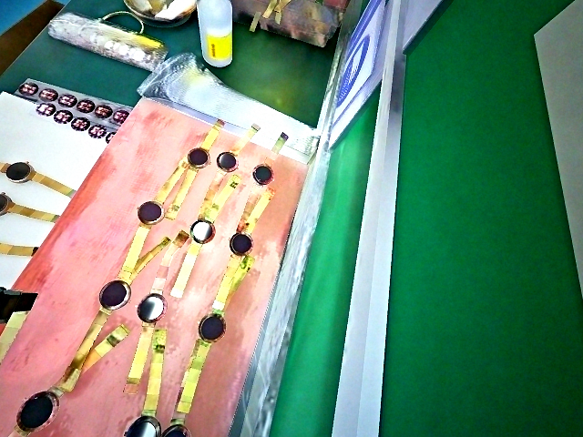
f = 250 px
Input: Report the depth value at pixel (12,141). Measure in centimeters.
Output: roughly 40.2 centimeters
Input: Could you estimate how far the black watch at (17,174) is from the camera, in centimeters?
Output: roughly 38.1 centimeters
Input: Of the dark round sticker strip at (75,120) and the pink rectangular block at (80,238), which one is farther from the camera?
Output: the dark round sticker strip
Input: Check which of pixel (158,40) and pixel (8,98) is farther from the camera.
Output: pixel (158,40)
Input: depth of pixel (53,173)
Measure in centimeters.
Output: roughly 40.6 centimeters
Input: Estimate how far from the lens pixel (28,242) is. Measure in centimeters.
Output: roughly 36.5 centimeters
